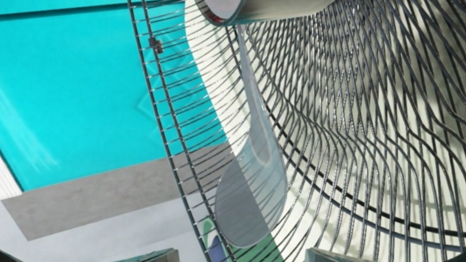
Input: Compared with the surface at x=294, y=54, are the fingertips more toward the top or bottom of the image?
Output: The fingertips are nearer the bottom of the image than the surface at x=294, y=54.
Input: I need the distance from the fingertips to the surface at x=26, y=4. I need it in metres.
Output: Distance is 0.419 metres.
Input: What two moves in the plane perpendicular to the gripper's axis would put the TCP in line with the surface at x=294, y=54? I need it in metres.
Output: Move the gripper 0.027 metres right and 0.029 metres up.
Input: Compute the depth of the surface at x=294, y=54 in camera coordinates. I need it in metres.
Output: Estimated at 0.201 metres.
